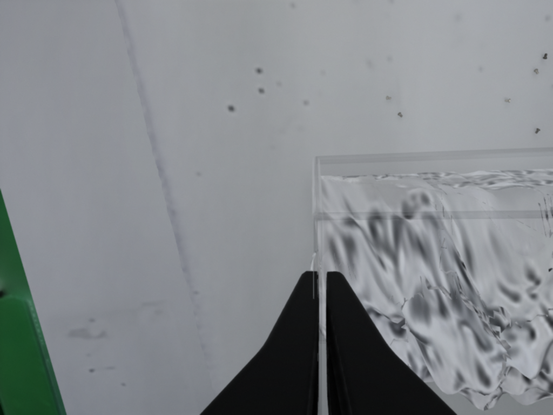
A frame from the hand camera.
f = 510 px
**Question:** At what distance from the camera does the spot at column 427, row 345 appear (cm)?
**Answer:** approx. 11.8 cm

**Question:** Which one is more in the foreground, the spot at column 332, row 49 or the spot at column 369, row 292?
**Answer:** the spot at column 369, row 292

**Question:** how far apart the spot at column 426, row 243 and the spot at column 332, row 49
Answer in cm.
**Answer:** approx. 7.9 cm

